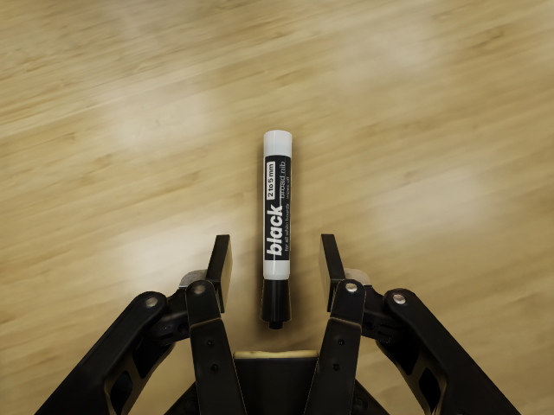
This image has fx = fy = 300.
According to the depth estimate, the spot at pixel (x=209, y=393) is 86 mm from the camera.
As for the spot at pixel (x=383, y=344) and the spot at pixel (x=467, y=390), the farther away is the spot at pixel (x=383, y=344).
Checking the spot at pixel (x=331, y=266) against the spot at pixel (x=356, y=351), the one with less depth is the spot at pixel (x=356, y=351).
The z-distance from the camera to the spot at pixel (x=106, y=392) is 94 mm.
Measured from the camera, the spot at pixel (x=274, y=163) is 186 mm away.
